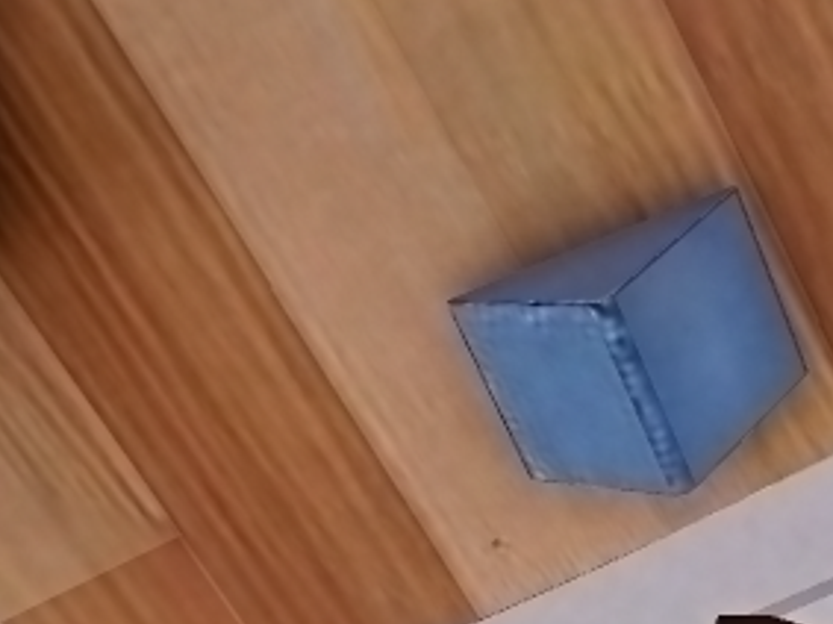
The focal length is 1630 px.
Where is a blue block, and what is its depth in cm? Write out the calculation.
Location: (654, 334)
Opposite edges: (503, 422), (784, 309)
Apparent size = sqrt((784 - 503)^2 + (422 - 309)^2) = 303 px
Real size: about 4.0 cm
Distance from the camera = focal length * real size / apparent size = 1630 * 4.0 / 303 = 21.5 cm
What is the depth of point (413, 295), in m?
0.212
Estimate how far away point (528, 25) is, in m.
0.198
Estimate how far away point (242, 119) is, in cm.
20.2
